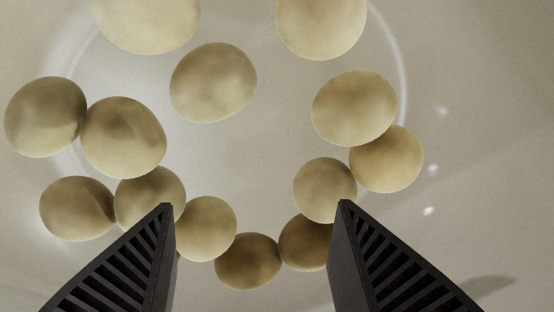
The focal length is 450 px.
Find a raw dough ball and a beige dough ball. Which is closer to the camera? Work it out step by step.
Raw dough ball: pixel (205, 68), depth ~ 14.9 cm
Beige dough ball: pixel (314, 181), depth ~ 18.6 cm
Compare the depths: 14.9 < 18.6
Answer: raw dough ball
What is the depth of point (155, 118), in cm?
17.2
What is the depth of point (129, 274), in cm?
10.3
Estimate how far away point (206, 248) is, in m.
0.193
